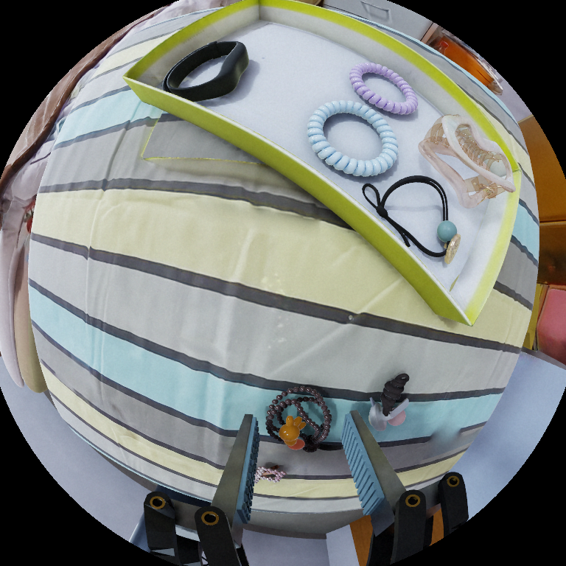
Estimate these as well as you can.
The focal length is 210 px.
Is my hand nearer to the pink beaded accessory or to the purple coil hair tie at (402,84)? the pink beaded accessory
Exercise: find the lateral displacement from the fingertips to the black cord hair tie at (444,233). right: 3 inches
I'm teleoperating. How do I nudge the gripper in its own frame to get to the blue coil hair tie at (342,163)? right: 1 inch / up: 6 inches / forward: 0 inches
